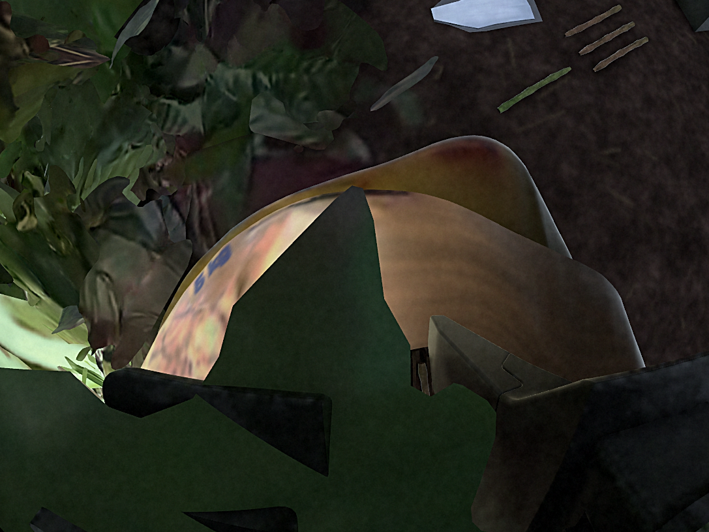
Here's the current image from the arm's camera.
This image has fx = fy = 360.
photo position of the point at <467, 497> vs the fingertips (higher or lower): Lower
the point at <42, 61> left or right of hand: Left
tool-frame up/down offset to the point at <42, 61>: 122 millimetres up
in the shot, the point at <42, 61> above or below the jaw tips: Above
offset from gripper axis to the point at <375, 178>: 11 millimetres to the left and 32 millimetres up
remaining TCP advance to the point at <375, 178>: 151 millimetres
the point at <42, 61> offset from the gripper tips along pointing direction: 61 millimetres
